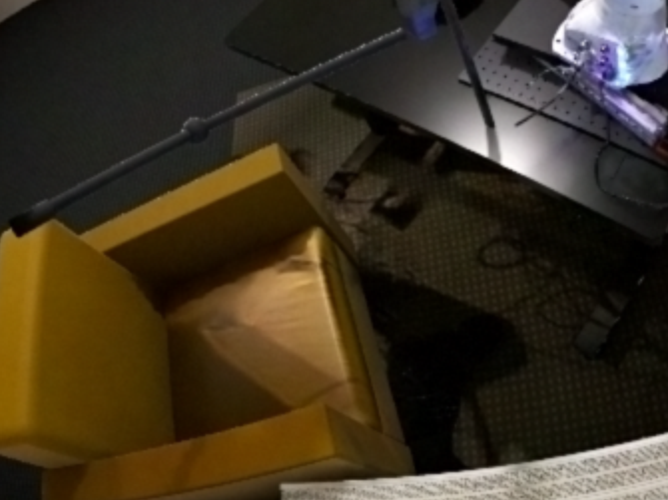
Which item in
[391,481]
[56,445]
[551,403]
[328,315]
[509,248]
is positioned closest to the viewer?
[391,481]

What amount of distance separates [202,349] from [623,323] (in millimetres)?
1138

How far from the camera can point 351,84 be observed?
1184 mm

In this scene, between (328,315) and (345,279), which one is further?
(345,279)

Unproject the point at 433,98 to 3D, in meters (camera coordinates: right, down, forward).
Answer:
(0.201, -0.298, 1.084)

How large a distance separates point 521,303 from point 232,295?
820 millimetres

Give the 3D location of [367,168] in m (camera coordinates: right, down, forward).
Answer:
(0.123, -0.293, 2.016)

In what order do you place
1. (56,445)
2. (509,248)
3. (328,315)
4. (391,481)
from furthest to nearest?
1. (509,248)
2. (328,315)
3. (56,445)
4. (391,481)

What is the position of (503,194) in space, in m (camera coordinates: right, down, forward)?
(0.548, -0.171, 1.767)

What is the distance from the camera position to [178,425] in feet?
4.401

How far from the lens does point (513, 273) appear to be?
1.639 meters

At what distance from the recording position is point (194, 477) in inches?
38.15

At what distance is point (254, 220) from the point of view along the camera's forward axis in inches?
55.64

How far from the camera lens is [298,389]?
1.246 meters

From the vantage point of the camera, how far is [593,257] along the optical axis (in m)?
1.560

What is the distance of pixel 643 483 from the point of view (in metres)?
0.760

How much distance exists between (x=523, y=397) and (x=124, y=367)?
103.9 centimetres

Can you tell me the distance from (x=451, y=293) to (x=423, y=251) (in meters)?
0.175

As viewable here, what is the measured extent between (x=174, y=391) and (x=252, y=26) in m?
0.988

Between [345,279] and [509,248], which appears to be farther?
[509,248]

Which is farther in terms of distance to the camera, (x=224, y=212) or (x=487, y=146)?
(x=224, y=212)

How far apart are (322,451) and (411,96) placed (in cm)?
69.8

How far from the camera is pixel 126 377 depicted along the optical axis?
4.181 feet
